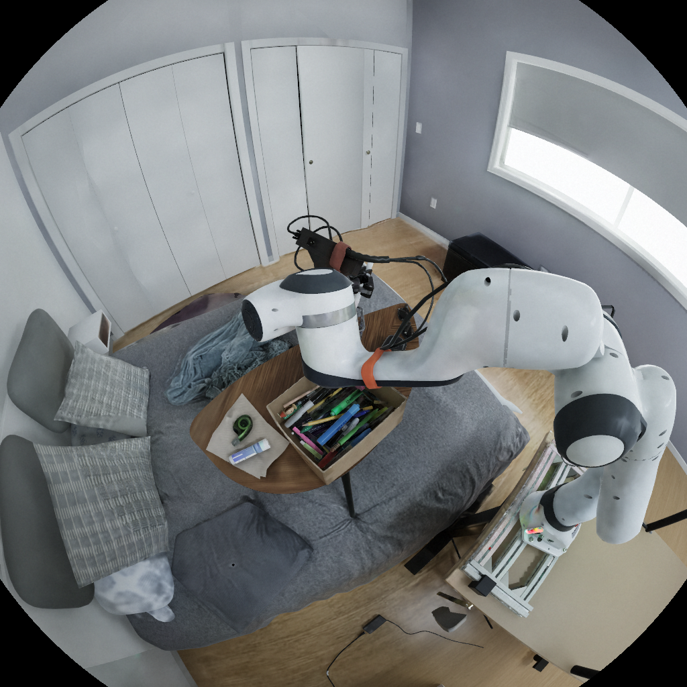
Q: the depth at the brown paper at 257,467?
A: Approximately 597 millimeters.
Q: how far is it the brown paper at 257,467 to the spot at pixel 176,380
A: Close to 866 millimeters.
Q: If you stretched a string from the spot at pixel 234,621 straight to the spot at pixel 349,301, how long would it be?
A: Best guess: 1117 millimeters.
Q: When you look at this photo, can you tell me which of the two, the spot at pixel 215,109 or the spot at pixel 126,431, is positioned farther away from the camera that took it?
A: Probably the spot at pixel 215,109.
Q: What is the direct line distance between the spot at pixel 273,189 and the spot at pixel 215,109?
A: I'd say 875 millimeters.
Q: Seen from the camera, which is farther off, the spot at pixel 176,380 or the spot at pixel 273,189?
A: The spot at pixel 273,189 is the more distant one.
